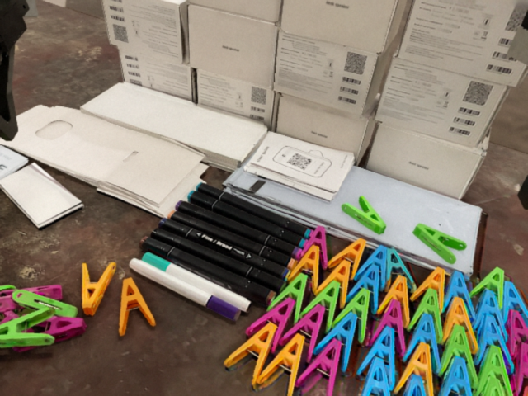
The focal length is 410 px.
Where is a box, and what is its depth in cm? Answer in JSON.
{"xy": [322, 62], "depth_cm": 49.0}
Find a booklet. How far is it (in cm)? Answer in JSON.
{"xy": [298, 160], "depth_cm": 54.0}
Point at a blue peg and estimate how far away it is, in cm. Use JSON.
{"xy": [341, 325], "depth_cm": 37.9}
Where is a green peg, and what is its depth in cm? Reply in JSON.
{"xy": [431, 305], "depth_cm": 40.4}
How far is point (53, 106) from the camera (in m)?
0.61
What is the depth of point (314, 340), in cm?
36.6
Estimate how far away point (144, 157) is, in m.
0.54
